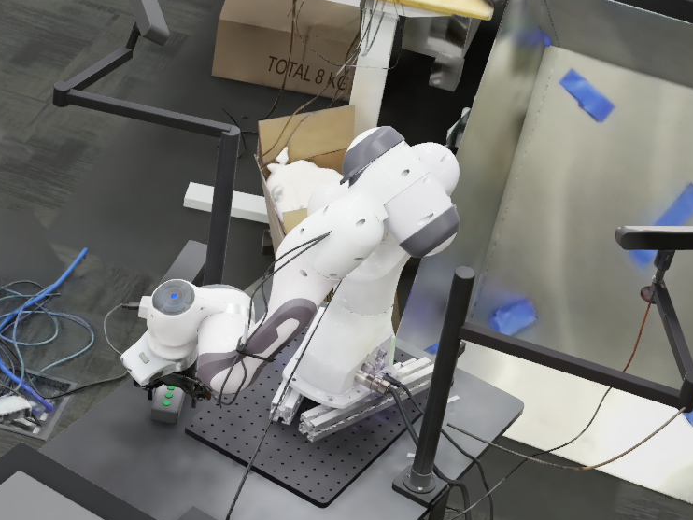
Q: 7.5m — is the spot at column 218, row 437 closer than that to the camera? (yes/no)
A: Yes.
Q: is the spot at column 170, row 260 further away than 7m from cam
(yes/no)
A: No.
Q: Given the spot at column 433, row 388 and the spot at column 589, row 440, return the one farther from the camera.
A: My answer is the spot at column 589, row 440.
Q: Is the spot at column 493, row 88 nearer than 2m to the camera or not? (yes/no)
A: No.
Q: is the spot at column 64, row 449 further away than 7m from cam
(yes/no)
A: No.
